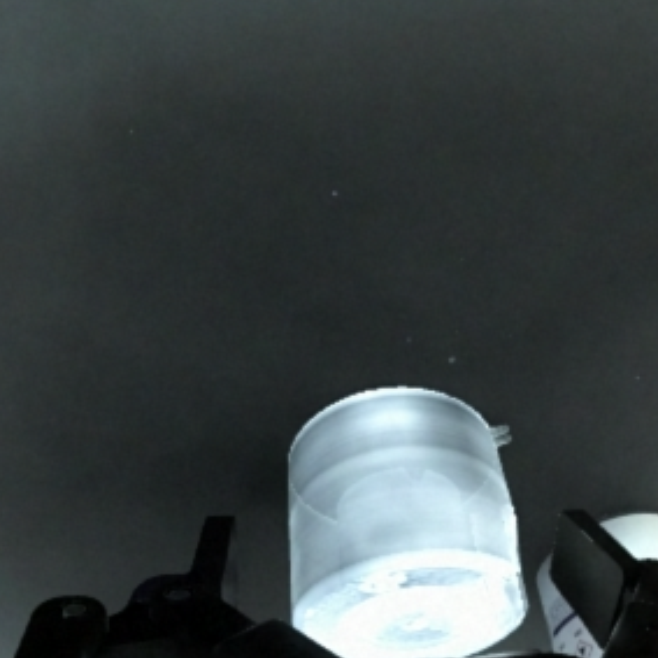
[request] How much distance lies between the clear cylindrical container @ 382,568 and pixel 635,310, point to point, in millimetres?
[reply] 89 mm.
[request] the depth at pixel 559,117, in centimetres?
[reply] 11.3 cm.
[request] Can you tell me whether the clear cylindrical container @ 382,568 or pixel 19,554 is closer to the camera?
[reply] The clear cylindrical container @ 382,568.
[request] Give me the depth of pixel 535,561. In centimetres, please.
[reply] 20.4 cm.
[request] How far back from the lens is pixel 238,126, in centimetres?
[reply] 11.3 cm.
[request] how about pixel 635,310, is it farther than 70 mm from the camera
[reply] Yep.
